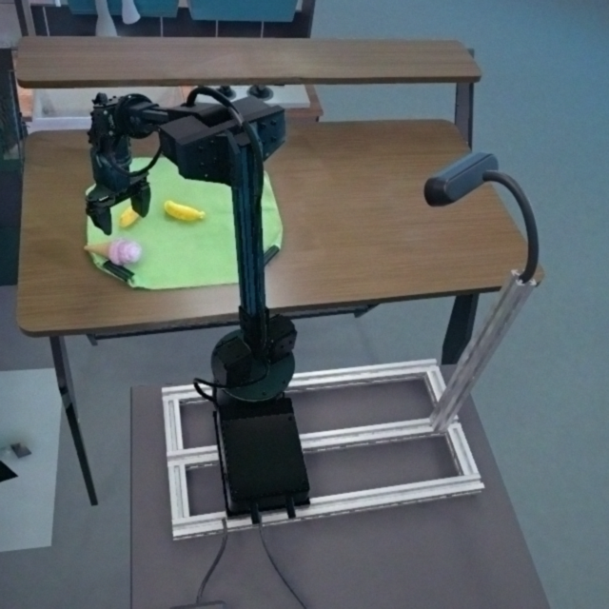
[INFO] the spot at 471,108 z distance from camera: 122.0 centimeters.
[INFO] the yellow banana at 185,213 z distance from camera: 99.7 centimeters.
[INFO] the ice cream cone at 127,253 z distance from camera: 90.3 centimeters.
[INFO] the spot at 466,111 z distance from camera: 128.2 centimeters.
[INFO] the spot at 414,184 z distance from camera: 114.6 centimeters.
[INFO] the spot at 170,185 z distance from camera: 105.8 centimeters.
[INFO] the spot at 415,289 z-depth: 98.5 centimeters.
